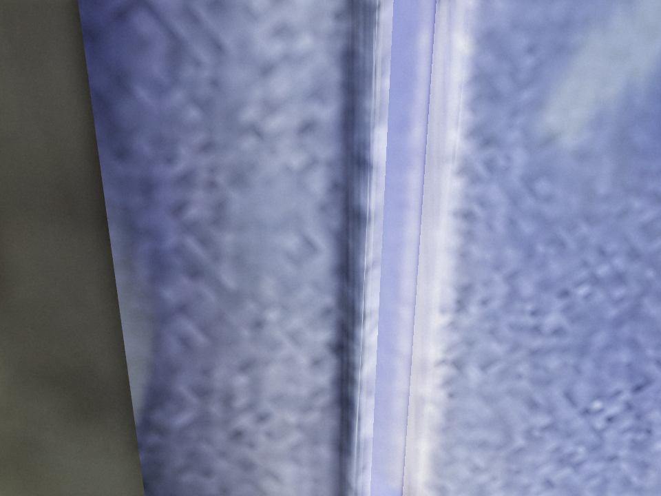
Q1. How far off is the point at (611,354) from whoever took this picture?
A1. 9.1 cm.

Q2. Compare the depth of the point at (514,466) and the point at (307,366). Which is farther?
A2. The point at (514,466).

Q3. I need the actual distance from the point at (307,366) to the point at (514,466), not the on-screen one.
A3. 3.5 cm.

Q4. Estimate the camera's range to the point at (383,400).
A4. 7.8 cm.

